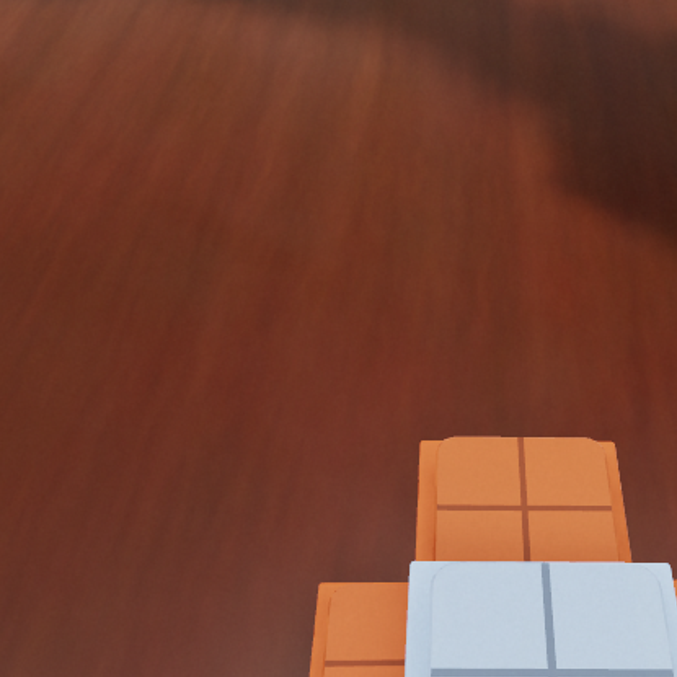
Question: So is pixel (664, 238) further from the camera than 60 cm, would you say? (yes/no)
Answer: no

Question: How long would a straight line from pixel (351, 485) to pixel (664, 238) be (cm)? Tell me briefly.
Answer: 12 cm or so.

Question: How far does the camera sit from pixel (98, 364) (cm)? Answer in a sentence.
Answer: I'd estimate 24 cm.

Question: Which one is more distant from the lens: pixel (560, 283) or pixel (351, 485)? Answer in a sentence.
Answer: My answer is pixel (560, 283).

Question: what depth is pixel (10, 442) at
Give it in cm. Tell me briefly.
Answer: Roughly 22 cm from the viewpoint.

